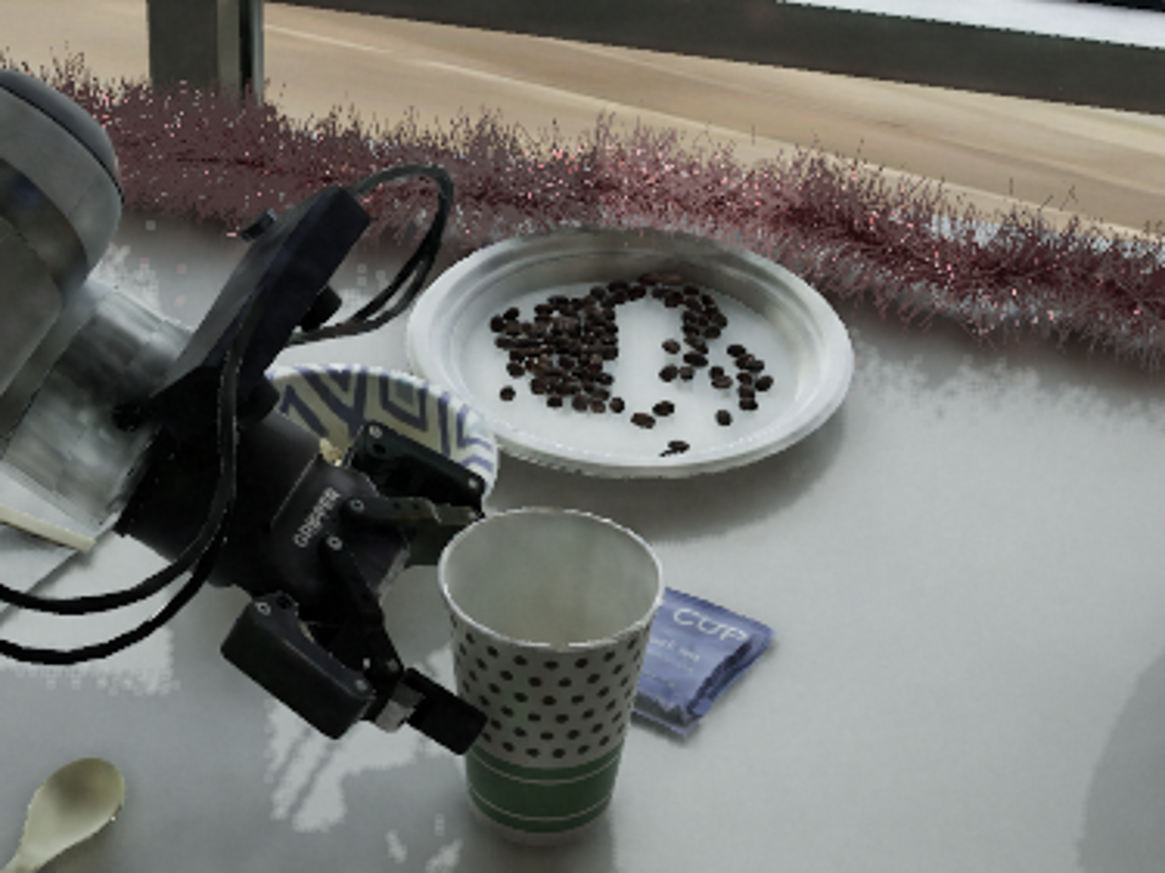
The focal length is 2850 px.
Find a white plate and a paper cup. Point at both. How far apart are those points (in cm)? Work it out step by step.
White plate: pixel (442, 346), depth ≈ 142.5 cm
Paper cup: pixel (526, 579), depth ≈ 116.7 cm
Offset across the image ≈ 10.2 cm
Depth offset = 142.5 - 116.7 = 25.8 cm
Distance = sqrt(offset across the image^2 + depth offset^2) = sqrt(10.2^2 + 25.8^2) = 27.7 cm
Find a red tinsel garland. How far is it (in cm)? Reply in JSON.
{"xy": [734, 206], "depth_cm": 150.4}
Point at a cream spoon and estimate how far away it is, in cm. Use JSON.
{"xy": [85, 799], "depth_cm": 116.0}
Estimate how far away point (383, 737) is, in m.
1.206
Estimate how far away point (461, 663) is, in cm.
111.8
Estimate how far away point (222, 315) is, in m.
1.092
